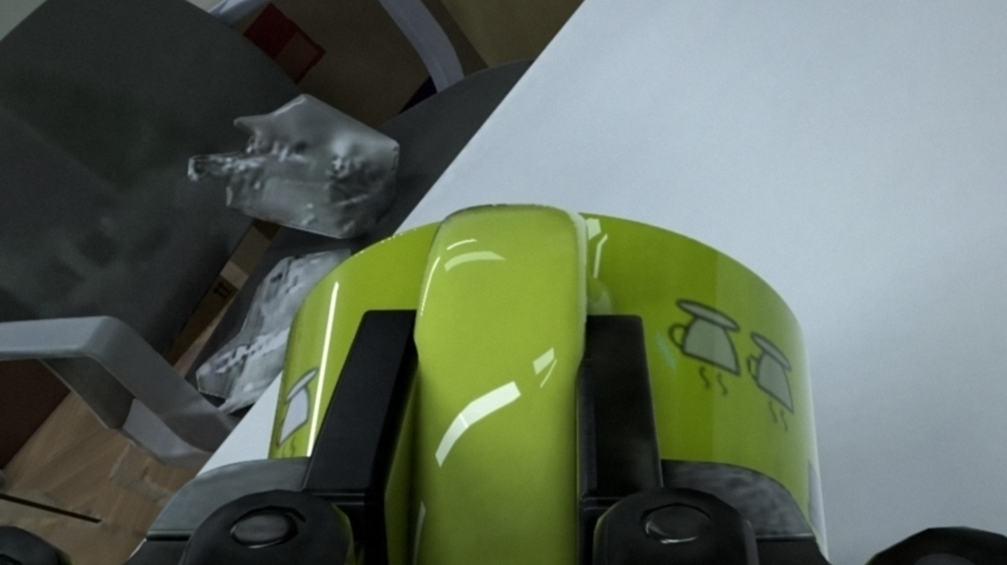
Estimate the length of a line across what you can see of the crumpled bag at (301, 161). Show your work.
Physical size ~ 14.8 cm
Edges: (269, 221), (331, 106)
Size in pixels = sqrt((331 - 269)**2 + (221 - 106)**2) = 131 px
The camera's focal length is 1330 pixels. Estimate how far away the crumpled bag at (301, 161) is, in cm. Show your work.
Distance from the camera = focal length * physical size / size in pixels = 1330 * 14.8 / 131 = 150.3 cm
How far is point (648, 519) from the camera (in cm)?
9.7
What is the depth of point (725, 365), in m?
0.178
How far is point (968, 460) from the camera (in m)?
0.248
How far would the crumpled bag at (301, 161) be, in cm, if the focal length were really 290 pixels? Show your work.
Distance from the camera = focal length * physical size / size in pixels = 290 * 14.8 / 131 = 32.8 cm
